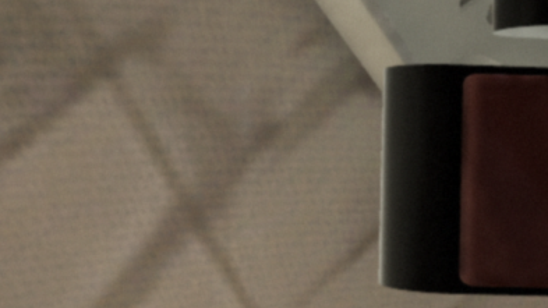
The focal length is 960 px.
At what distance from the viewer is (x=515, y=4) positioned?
0.119 metres

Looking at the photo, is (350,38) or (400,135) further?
(350,38)

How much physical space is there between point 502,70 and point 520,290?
0.025 meters

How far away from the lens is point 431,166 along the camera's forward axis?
4.30 inches

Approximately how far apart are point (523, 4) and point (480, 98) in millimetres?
18

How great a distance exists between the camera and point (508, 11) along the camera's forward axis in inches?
4.72

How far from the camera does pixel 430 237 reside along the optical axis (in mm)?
109

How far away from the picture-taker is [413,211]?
0.110 m

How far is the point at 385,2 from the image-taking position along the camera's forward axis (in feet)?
0.505

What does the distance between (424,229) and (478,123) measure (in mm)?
13

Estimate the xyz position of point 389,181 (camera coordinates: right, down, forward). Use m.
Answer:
(0.014, 0.003, 0.113)

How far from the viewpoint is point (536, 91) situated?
0.351 feet

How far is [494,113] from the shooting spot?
10.7 centimetres

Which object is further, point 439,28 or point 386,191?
point 439,28

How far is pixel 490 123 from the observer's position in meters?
0.107

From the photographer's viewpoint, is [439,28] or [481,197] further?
[439,28]

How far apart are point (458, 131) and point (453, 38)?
2.24 inches

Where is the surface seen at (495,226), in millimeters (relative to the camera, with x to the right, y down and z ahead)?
(24, 8, 107)

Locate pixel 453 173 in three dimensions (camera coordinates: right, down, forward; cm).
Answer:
(2.0, 0.2, 10.9)
